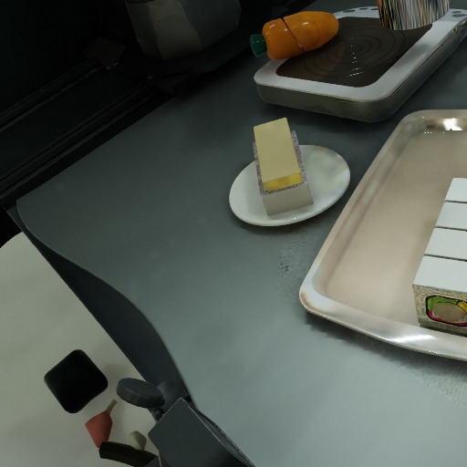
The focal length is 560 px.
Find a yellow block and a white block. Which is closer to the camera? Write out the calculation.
Yellow block: at (282, 151), depth ≈ 43.0 cm
White block: at (452, 247), depth ≈ 31.1 cm
Comparison: 31.1 < 43.0
Closer to the camera: white block
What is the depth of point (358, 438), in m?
0.292
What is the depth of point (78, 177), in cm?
58.7
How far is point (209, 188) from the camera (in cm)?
49.7
